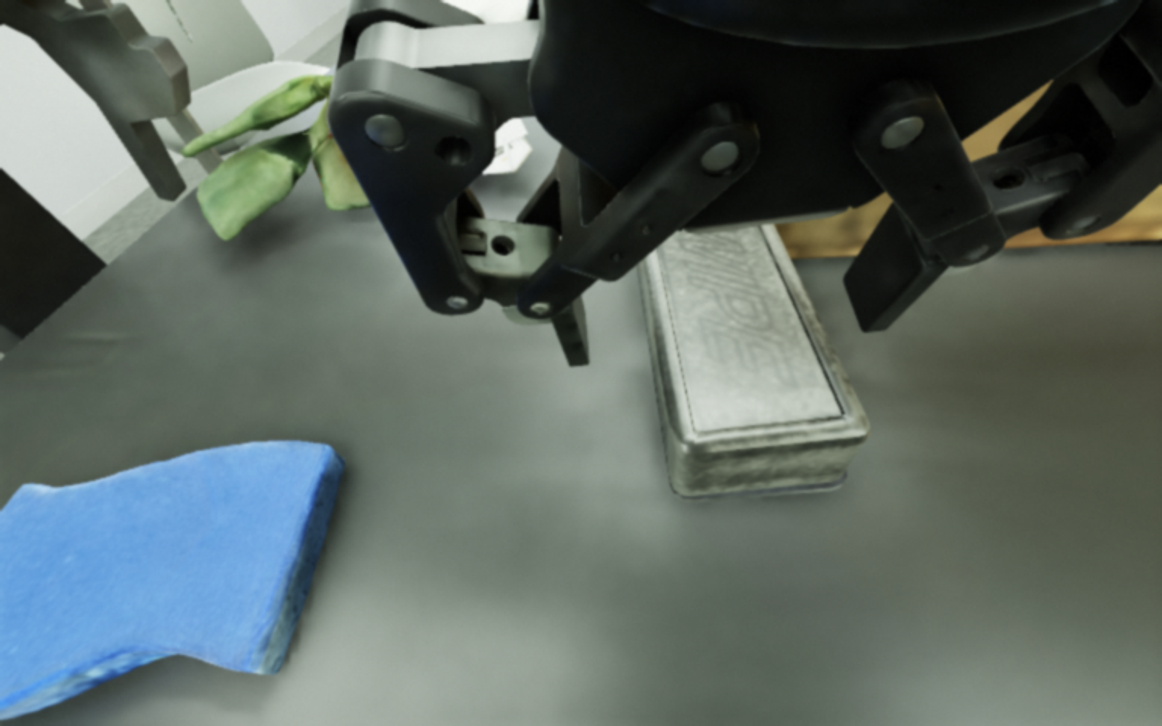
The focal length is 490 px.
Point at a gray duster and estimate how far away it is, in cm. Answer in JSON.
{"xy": [739, 431], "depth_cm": 12.9}
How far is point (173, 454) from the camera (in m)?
0.19
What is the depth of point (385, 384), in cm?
20.1
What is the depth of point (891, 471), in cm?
14.7
